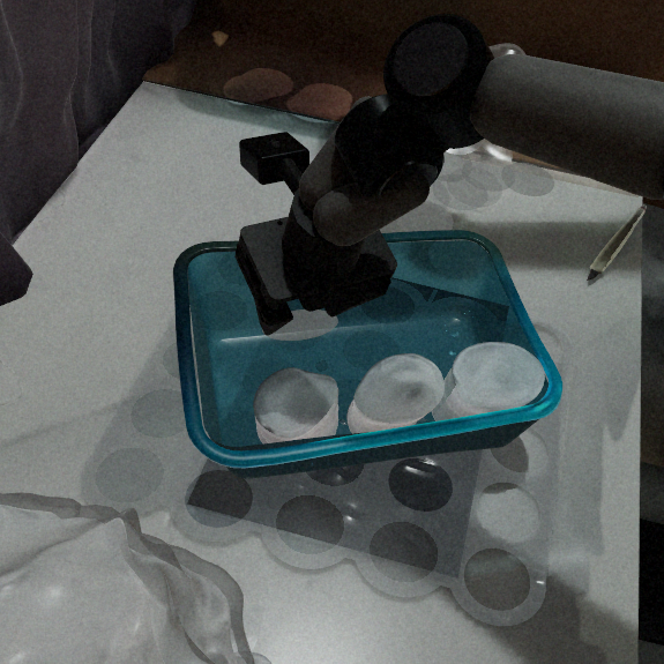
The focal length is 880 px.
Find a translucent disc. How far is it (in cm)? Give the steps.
Location: (490, 188)
Endpoints: (448, 177), (500, 195)
Size in the image = √((500 − 448)² + (195 − 177)²) = 55 px
Physical size ≈ 6.1 cm
Distance = focal length × physical size / size in the image = 880 × 6.1 / 55 = 97.6 cm
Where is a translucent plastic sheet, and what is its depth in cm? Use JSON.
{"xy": [338, 517], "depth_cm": 67.1}
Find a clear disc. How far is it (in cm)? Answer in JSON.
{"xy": [524, 173], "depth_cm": 101.9}
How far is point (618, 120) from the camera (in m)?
0.461
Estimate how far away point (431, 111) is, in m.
0.508
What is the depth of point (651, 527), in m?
1.362
